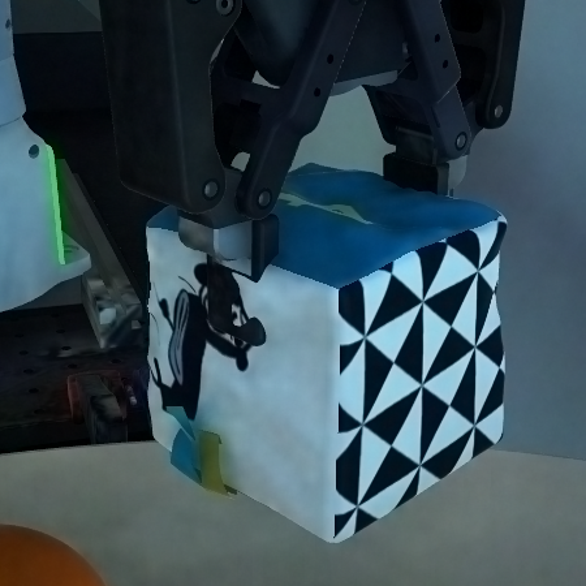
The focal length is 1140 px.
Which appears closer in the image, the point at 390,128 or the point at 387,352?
the point at 387,352

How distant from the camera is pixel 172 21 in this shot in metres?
0.254

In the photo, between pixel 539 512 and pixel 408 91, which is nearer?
pixel 408 91

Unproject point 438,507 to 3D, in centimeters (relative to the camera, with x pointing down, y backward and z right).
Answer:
(8.1, -43.2, 5.5)

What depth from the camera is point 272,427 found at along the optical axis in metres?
0.316

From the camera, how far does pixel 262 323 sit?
308mm

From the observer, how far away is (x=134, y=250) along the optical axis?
0.881 meters

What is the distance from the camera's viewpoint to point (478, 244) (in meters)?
0.324

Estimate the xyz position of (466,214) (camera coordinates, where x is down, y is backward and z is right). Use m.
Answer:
(-0.023, -0.333, 0.051)

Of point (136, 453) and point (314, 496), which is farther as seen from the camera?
point (136, 453)

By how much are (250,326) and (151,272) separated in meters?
0.044

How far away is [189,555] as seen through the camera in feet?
1.309

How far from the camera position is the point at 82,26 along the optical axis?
1.299 meters

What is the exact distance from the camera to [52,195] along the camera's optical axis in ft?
2.286

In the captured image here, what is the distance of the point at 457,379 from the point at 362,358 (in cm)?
4.7

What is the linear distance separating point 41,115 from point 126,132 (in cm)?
103.5

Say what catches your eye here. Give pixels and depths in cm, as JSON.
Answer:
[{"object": "plush cube", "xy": [409, 276], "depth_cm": 30.5}]

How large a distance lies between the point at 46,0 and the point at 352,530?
1289 millimetres
